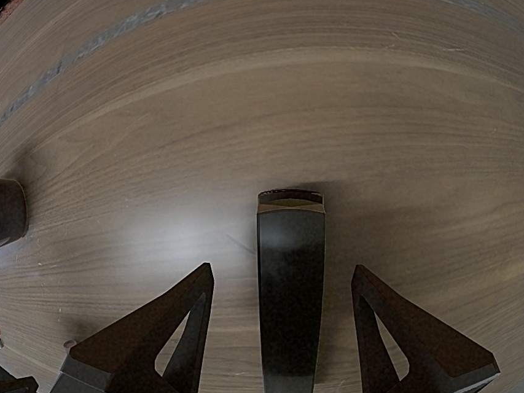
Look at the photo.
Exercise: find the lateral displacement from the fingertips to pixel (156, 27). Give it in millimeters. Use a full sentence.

The sideways correction needed to align the end effector with pixel (156, 27) is 98 mm left.

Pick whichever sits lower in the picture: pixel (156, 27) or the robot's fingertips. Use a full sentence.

The robot's fingertips are lower in the picture.

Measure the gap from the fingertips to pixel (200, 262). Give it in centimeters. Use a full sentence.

Pixel (200, 262) is located 6.5 cm from the end effector's fingertips.

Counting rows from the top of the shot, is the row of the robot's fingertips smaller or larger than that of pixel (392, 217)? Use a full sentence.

The row number is larger for the robot's fingertips.

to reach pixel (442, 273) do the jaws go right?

Yes

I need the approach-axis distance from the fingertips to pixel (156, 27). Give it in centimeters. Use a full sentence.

The approach-axis offset between the TCP and pixel (156, 27) is 10.4 cm.

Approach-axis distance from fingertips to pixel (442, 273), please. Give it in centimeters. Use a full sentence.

In the gripper's forward direction, the gap from the tips to pixel (442, 273) measures 2.4 cm.

